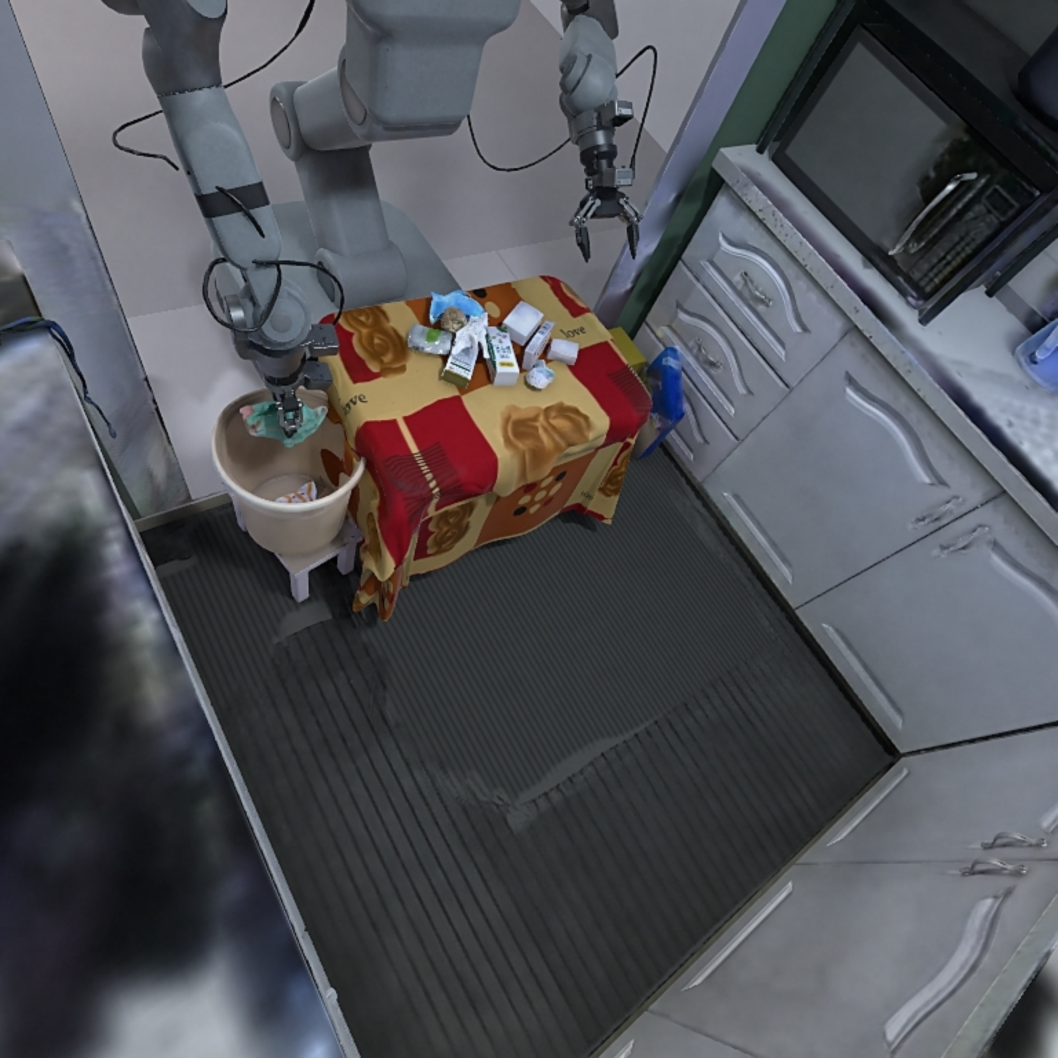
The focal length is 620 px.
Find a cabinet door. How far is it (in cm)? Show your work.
Location: (856, 416)
Opposite edges: (773, 409), (899, 549)
Span in the image = sqrt((899 - 773)**2 + (549 - 409)**2) = 188 px
Real span ~ 44.9 cm
Distance from the camera = focal length * real span / span in the image = 620 * 44.9 / 188 = 148.1 cm
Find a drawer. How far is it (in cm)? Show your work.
Location: (773, 321)
Opposite edges: (702, 220), (824, 356)
Span in the image = sqrt((824 - 702)**2 + (356 - 220)**2) = 183 px
Real span ~ 46.6 cm
Distance from the camera = focal length * real span / span in the image = 620 * 46.6 / 183 = 157.9 cm
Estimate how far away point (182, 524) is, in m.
1.480
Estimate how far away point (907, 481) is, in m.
1.383
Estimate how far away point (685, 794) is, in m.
1.512
